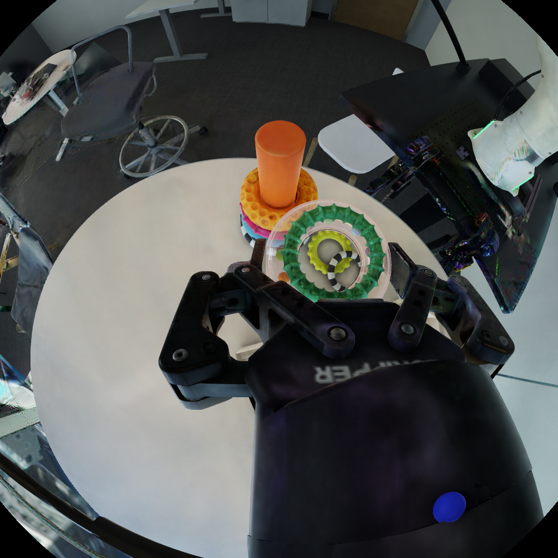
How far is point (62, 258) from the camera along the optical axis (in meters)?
0.35

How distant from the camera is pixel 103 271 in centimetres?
34.4

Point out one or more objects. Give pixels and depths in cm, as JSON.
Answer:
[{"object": "ring holder", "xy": [285, 171], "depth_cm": 18.7}, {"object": "yellow green ring", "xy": [339, 237], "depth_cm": 34.7}, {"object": "chair", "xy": [109, 104], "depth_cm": 77.2}, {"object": "striped ring", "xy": [331, 274], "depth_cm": 33.0}]

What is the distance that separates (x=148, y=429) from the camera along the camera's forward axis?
0.31m

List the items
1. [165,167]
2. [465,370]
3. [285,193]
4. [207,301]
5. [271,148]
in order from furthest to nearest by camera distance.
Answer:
[165,167] → [285,193] → [271,148] → [207,301] → [465,370]

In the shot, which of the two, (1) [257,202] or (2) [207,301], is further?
(1) [257,202]

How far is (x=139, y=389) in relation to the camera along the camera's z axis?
1.052 feet

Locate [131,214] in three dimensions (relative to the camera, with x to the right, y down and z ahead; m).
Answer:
(-0.253, -0.111, 0.358)

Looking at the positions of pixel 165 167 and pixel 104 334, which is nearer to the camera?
pixel 104 334

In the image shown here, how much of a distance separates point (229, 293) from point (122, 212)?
0.37 metres

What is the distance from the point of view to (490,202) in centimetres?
39.0

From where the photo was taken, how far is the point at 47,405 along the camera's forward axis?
30.3 centimetres

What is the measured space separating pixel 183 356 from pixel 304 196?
0.743ft

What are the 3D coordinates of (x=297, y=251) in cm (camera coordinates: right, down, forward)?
(1.0, -1.5, 13.8)

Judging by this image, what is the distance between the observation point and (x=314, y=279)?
34.9cm

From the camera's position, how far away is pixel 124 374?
0.32m

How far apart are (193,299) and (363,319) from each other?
6.8 cm

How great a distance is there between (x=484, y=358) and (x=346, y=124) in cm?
134.5
